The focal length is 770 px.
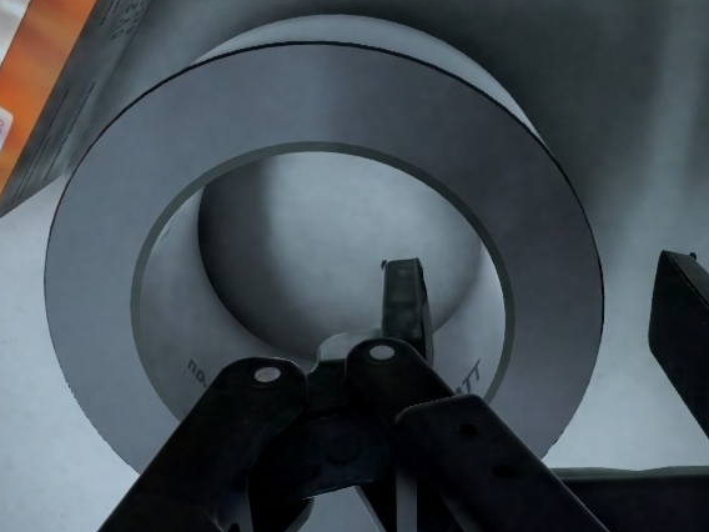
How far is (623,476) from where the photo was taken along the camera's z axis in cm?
9.9

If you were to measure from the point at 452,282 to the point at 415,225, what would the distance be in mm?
20

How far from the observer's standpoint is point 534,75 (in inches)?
7.36

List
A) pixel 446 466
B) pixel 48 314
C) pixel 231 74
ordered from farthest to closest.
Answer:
pixel 48 314 > pixel 231 74 > pixel 446 466

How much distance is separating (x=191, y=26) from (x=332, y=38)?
0.195 ft

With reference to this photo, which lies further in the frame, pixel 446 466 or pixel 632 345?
pixel 632 345

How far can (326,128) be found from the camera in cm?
14.3

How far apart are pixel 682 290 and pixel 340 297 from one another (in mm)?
94

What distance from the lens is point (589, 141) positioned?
0.193 meters

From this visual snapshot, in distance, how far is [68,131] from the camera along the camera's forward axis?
0.601 feet

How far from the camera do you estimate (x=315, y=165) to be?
0.199m

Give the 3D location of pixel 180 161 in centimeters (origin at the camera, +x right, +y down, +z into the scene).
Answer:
(-3.3, -2.0, 14.8)

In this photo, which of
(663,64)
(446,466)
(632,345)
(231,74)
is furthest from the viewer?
(632,345)

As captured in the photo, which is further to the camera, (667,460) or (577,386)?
(667,460)

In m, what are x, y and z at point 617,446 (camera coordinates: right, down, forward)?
(0.079, 0.054, 0.229)

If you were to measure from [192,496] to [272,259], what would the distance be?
0.396 ft

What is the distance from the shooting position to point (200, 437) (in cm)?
10.5

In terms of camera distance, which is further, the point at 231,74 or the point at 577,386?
the point at 577,386

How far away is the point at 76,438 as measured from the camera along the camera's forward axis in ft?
0.780

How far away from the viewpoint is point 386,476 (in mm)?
128

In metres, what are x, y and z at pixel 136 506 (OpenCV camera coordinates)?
(-0.026, 0.029, 0.093)

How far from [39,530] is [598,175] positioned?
0.680 feet
